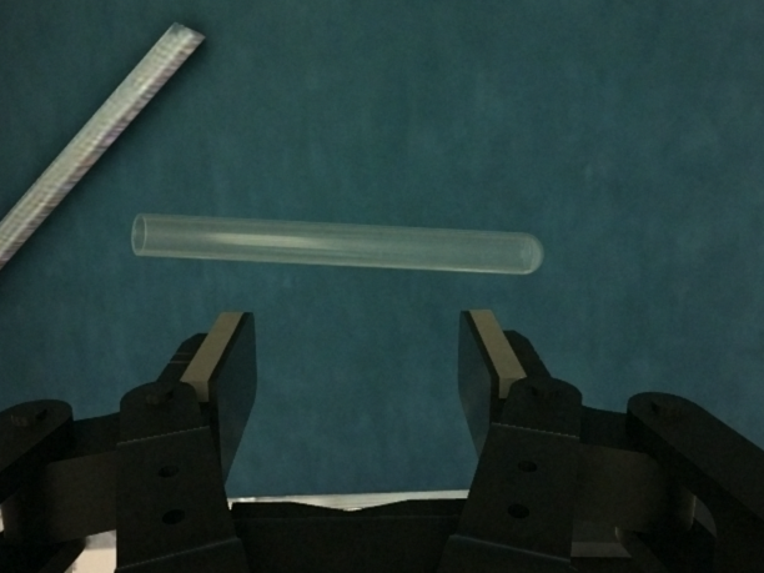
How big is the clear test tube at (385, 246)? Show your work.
Physical size ≈ 19.8 cm
Edges: (131, 234), (544, 254)
Size in pixels = √((544 − 131)² + (254 − 234)²) = 413 px
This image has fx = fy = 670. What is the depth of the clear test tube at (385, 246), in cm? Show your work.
Distance = focal length × physical size ÷ size in pixels = 670 × 19.8 ÷ 413 = 32.1 cm
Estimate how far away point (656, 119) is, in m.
0.332
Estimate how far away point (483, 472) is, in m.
0.082
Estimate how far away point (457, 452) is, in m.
0.371
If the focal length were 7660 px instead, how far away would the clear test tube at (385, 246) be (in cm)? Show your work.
Distance = focal length × physical size ÷ size in pixels = 7660 × 19.8 ÷ 413 = 367.2 cm
